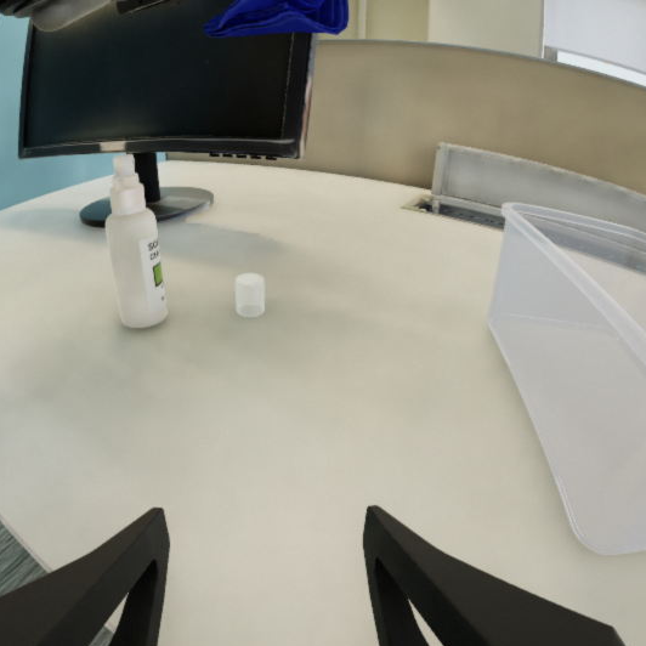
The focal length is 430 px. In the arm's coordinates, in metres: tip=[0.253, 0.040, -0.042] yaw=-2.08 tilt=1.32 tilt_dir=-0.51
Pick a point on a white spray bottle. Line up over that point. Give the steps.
White spray bottle: at (137, 230)
Spot straight below the gripper: (269, 601)
Offset right in the image ≈ -0.084 m
Offset up in the image ≈ 0.202 m
Image right, in the arm's axes = (cos(yaw), sin(yaw)) = (cos(-2.08), sin(-2.08)) = (-0.487, -0.873)
Image up, in the arm's axes = (-sin(yaw), cos(yaw)) = (0.873, -0.487)
Move = offset right × image right + offset up × image up = -0.084 × (-0.487, -0.873) + 0.202 × (0.873, -0.487) = (0.217, -0.025) m
Goal = tip + move = (0.253, 0.040) + (0.217, -0.025) = (0.470, 0.015) m
Distance to move = √(0.217² + (-0.025)²) = 0.218 m
Lined up already (within 0.02 m)? 0.218 ≥ 0.02, so no
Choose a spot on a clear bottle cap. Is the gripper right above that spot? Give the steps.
Clear bottle cap: at (248, 306)
Spot straight below the gripper: (269, 601)
Offset right in the image ≈ -0.012 m
Offset up in the image ≈ 0.213 m
Image right, in the arm's axes = (cos(yaw), sin(yaw)) = (cos(-2.08), sin(-2.08)) = (-0.487, -0.873)
Image up, in the arm's axes = (-sin(yaw), cos(yaw)) = (0.873, -0.487)
Move = offset right × image right + offset up × image up = -0.012 × (-0.487, -0.873) + 0.213 × (0.873, -0.487) = (0.192, -0.093) m
Goal = tip + move = (0.253, 0.040) + (0.192, -0.093) = (0.445, -0.053) m
Distance to move = √(0.192² + (-0.093)²) = 0.213 m
Lined up (within 0.02 m)? 0.213 ≥ 0.02, so no
